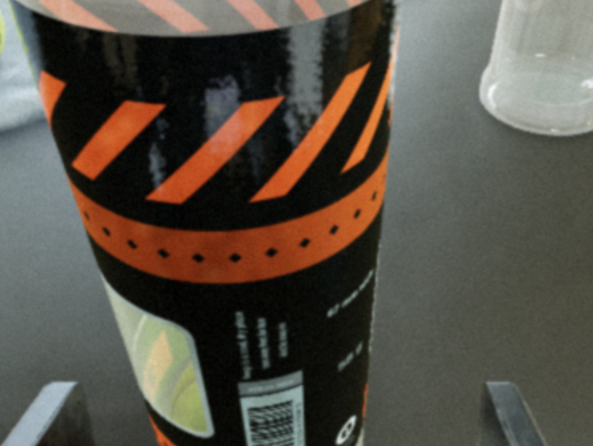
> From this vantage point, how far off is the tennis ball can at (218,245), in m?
Around 0.125 meters.
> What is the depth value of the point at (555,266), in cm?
Maybe 33.8 centimeters.
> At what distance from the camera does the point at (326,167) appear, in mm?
121 millimeters.
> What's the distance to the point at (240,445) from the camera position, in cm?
17.3 centimeters or so.
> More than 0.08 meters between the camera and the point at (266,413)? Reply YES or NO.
YES
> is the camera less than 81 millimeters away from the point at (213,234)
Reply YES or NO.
NO
